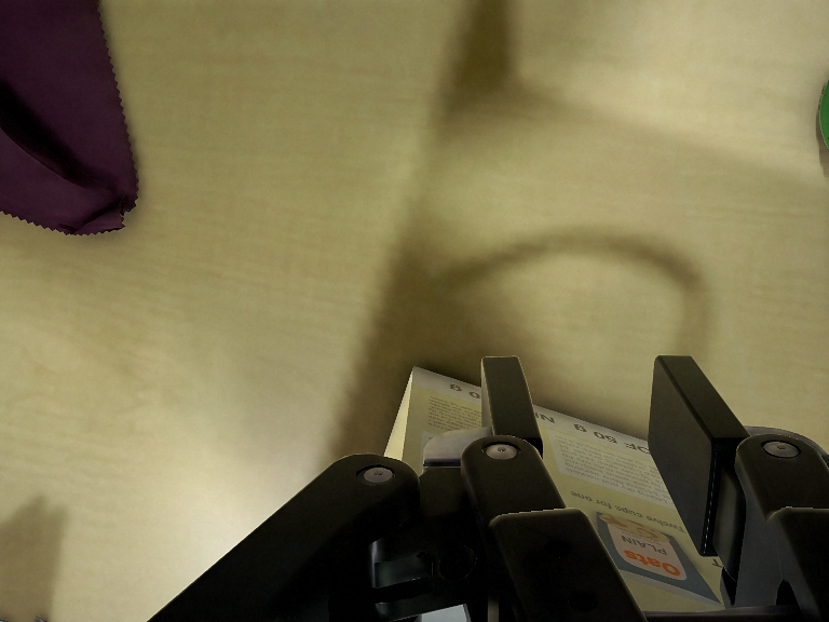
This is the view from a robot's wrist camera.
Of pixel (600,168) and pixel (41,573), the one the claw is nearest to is pixel (600,168).
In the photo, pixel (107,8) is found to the left of the gripper.
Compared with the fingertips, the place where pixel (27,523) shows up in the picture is lower.
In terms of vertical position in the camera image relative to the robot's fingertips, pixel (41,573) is further down.
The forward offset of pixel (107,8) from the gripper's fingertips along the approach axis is 26 cm.
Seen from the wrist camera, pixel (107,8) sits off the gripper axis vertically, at 8 cm up.
